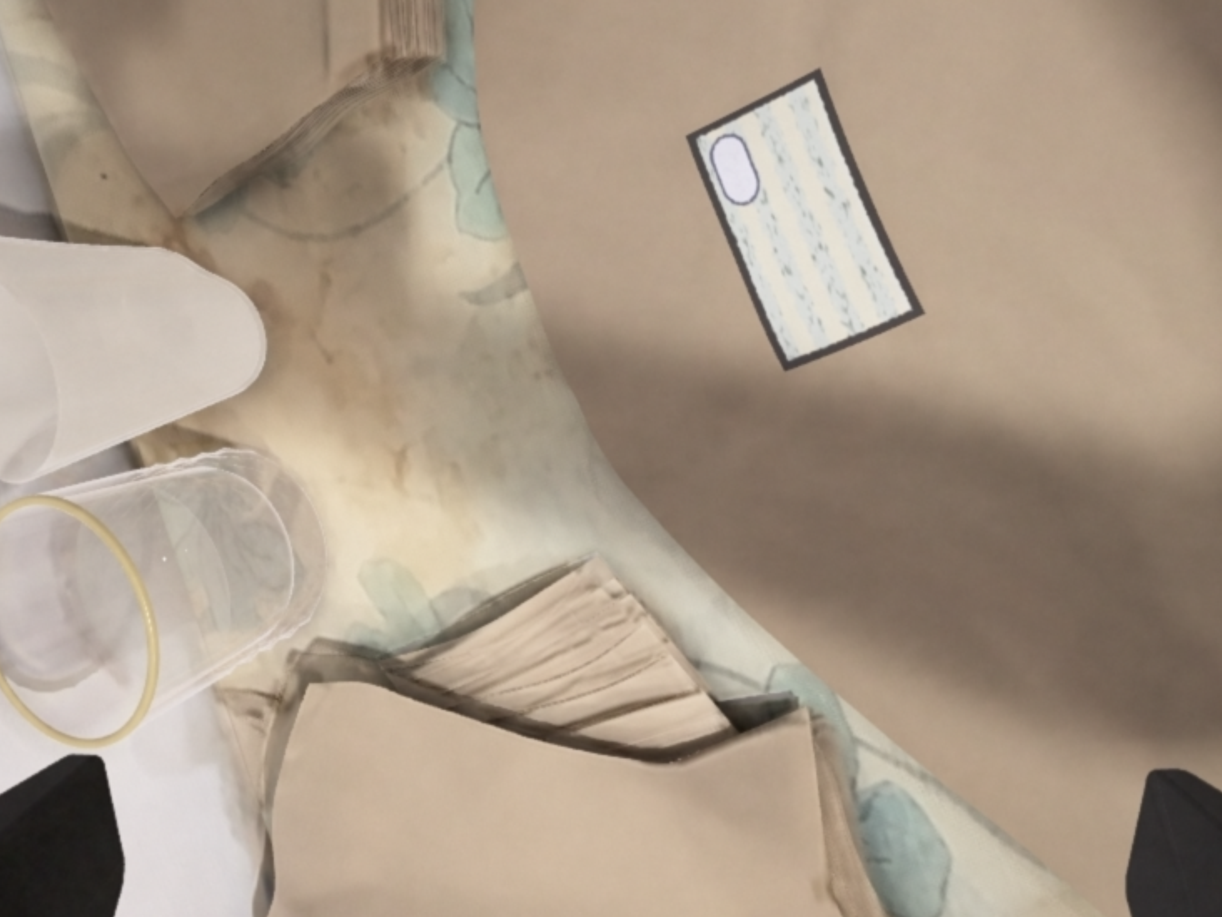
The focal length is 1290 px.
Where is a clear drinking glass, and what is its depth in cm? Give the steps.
Pixel: (216, 592)
Endpoints: (122, 473), (179, 702)
Apparent size = sqrt((179 - 122)^2 + (702 - 473)^2) = 236 px
Real size: about 8.3 cm
Distance from the camera = focal length * real size / apparent size = 1290 * 8.3 / 236 = 45.4 cm
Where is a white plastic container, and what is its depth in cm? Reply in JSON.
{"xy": [164, 336], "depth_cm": 45.0}
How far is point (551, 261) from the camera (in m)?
0.438
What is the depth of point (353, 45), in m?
0.423
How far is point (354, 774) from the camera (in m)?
0.485
